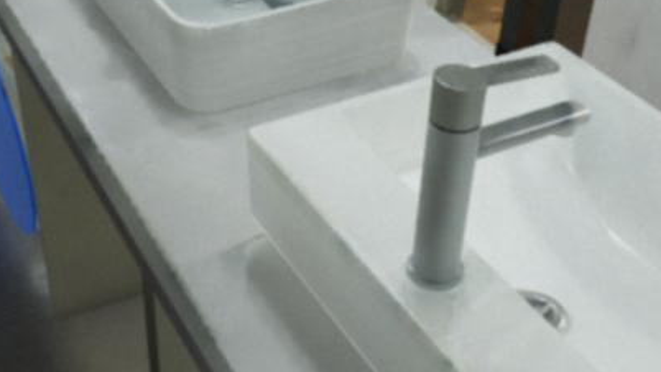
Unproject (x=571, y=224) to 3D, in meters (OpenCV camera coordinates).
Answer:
(0.262, 0.041, 1.125)

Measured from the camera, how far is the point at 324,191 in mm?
973

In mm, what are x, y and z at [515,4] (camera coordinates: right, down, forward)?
(332, -328, 1828)

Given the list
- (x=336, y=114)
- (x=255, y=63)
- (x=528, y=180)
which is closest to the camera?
(x=336, y=114)

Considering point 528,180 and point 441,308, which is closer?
point 441,308

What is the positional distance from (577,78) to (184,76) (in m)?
0.49

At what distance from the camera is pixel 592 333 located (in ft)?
3.30

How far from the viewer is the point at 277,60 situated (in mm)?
1334

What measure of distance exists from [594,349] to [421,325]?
0.23 metres

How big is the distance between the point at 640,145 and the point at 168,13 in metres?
0.59

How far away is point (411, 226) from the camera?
93.9 cm

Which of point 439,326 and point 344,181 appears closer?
point 439,326

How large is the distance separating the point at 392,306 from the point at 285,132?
0.846 feet

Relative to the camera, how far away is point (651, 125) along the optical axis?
3.619ft

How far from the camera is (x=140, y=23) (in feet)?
4.53

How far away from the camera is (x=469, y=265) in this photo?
2.954 feet

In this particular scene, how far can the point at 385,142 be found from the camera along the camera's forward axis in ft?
3.65
